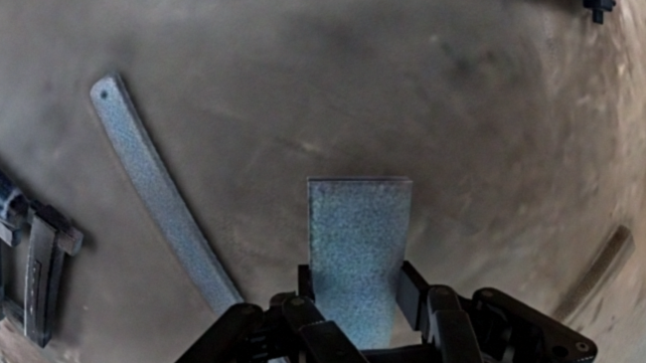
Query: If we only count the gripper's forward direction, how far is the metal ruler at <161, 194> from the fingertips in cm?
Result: 7.3 centimetres.
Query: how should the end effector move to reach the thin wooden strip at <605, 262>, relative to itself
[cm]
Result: That's 32.3 centimetres to the right, 3.9 centimetres down and 7.0 centimetres forward.
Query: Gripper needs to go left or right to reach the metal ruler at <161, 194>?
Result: Confirmed: left.
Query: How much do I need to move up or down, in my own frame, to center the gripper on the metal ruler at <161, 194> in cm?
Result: Estimate: 3.3 centimetres up.
